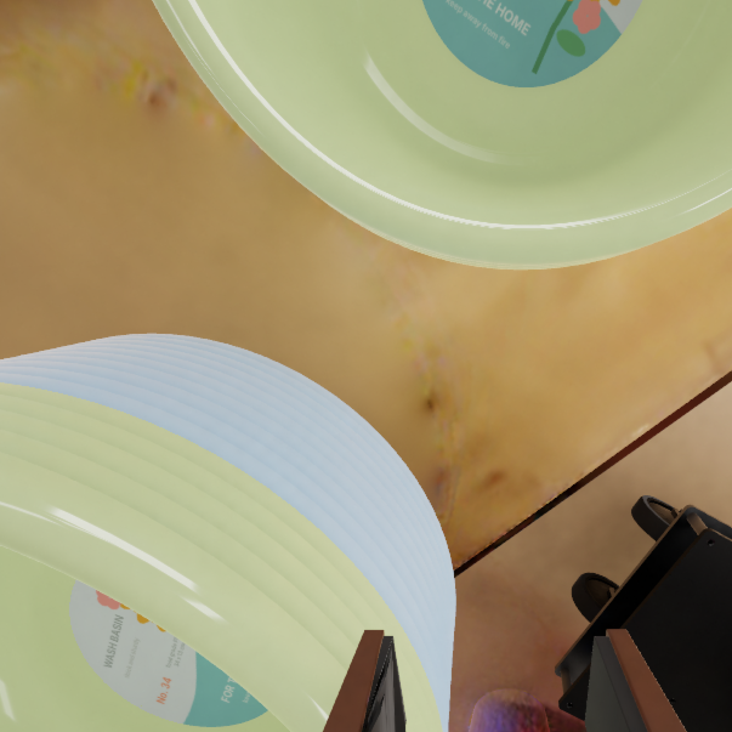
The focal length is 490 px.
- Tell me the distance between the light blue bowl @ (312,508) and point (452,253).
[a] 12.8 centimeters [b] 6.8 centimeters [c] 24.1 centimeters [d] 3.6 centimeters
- a
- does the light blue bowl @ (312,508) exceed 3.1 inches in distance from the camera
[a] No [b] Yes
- b
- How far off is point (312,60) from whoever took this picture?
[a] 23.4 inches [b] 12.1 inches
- b
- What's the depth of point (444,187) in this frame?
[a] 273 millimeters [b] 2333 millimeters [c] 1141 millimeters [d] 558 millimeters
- a
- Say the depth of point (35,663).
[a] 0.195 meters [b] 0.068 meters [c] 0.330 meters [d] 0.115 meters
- c
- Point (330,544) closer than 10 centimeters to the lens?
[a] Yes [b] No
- b
